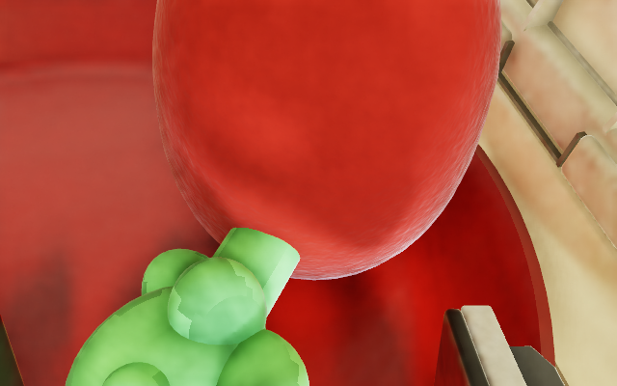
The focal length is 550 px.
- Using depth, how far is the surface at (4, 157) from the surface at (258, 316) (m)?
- 0.121 m
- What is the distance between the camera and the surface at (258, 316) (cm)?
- 9.7 cm
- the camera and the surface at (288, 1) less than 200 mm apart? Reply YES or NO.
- YES
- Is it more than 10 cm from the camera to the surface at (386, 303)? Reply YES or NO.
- YES
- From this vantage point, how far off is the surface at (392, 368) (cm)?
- 14.3 cm
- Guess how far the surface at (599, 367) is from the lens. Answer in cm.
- 13.7 cm
